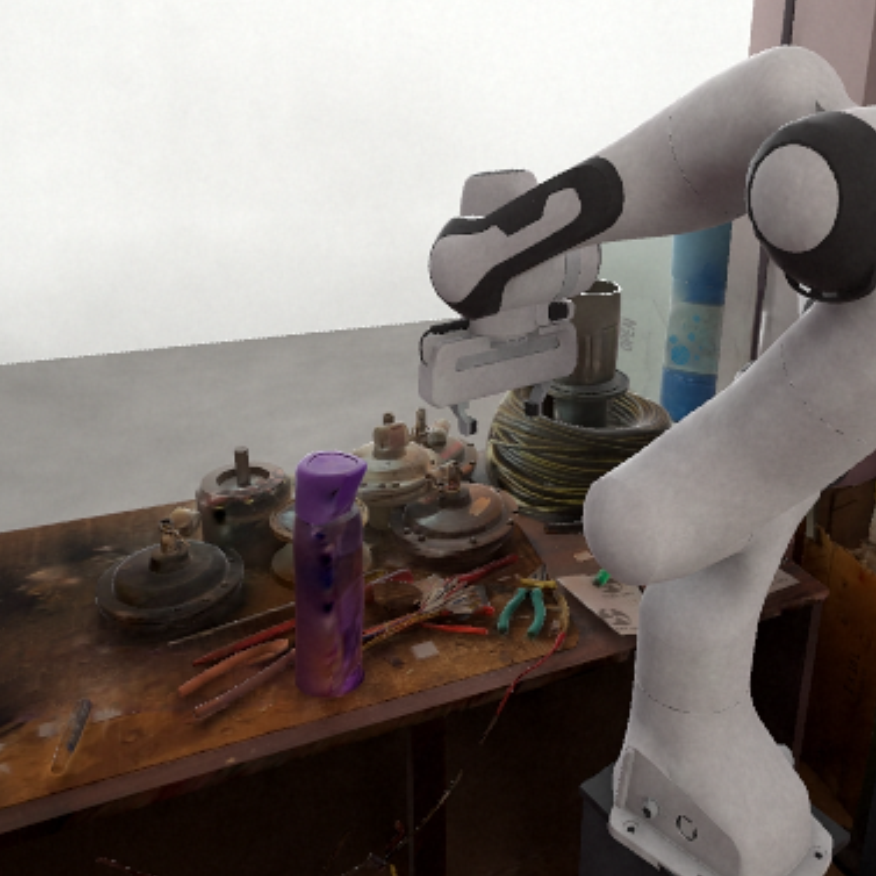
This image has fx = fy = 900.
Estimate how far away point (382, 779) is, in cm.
134.6
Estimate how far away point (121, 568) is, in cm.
115.7
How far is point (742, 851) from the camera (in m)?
0.788
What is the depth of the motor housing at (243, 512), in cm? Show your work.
Physical size ≈ 13.2 cm
Opposite edges: (222, 545), (275, 465)
Size in the image = √((275 − 222)² + (545 − 465)²) = 96 px
Distance = focal length × physical size ÷ size in the image = 900 × 13.2 ÷ 96 = 123.8 cm
